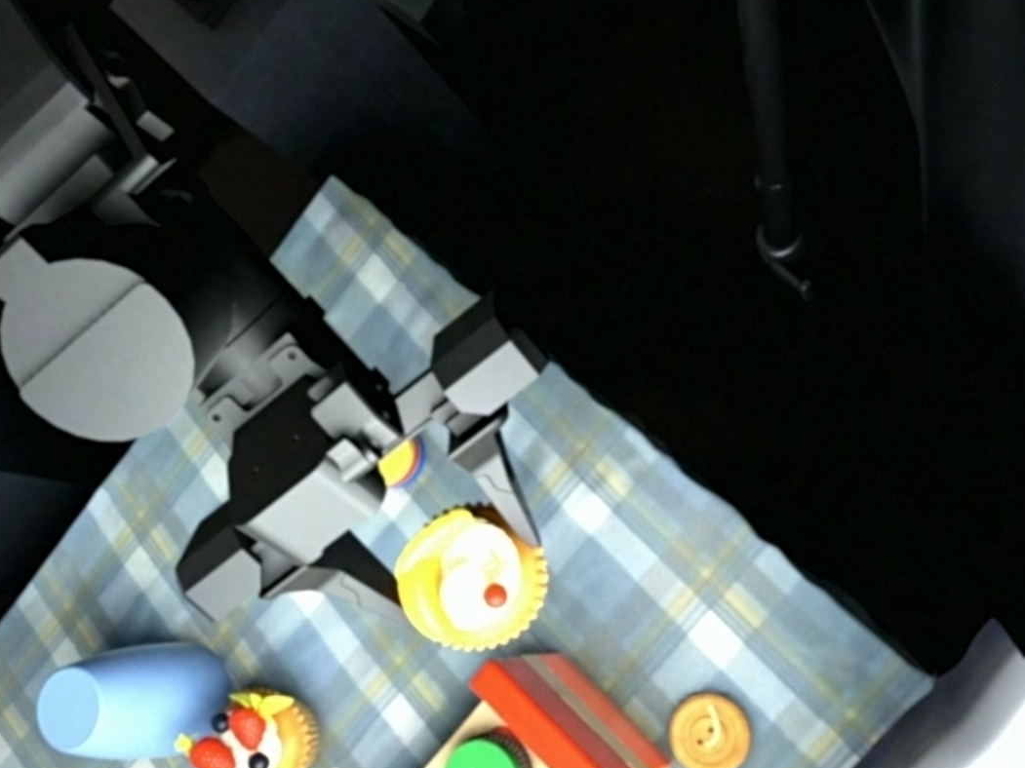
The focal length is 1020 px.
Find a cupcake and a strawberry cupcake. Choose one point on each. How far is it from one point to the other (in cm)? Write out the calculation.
Cupcake: pixel (464, 558), depth: about 45.2 cm
Strawberry cupcake: pixel (255, 762), depth: about 61.5 cm
Offset across the image: about 19.4 cm
Depth offset = 61.5 - 45.2 = 16.3 cm
Distance = sqrt(offset across the image^2 + depth offset^2) = sqrt(19.4^2 + 16.3^2) = 25.3 cm
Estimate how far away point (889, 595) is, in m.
1.277
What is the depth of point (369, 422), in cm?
35.5
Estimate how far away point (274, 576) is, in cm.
44.0
